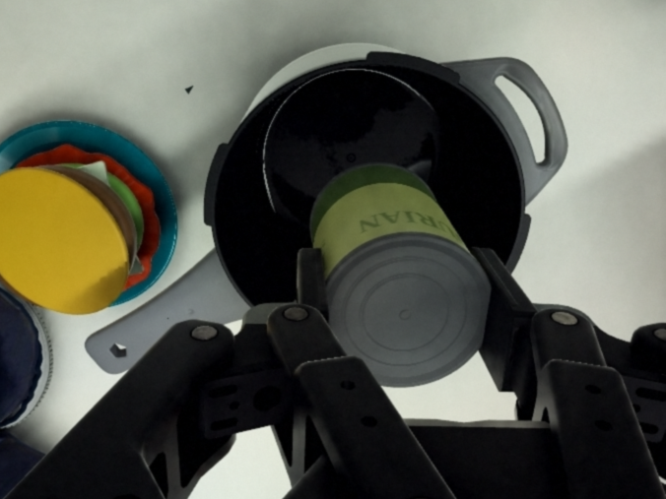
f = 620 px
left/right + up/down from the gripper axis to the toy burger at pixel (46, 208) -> Left: 13.2 centimeters, down: 1.3 centimeters.
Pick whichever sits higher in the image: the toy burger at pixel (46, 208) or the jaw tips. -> The toy burger at pixel (46, 208).
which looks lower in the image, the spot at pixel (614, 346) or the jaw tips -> The spot at pixel (614, 346).
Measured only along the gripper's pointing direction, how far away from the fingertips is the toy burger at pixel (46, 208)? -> 9.0 centimeters.
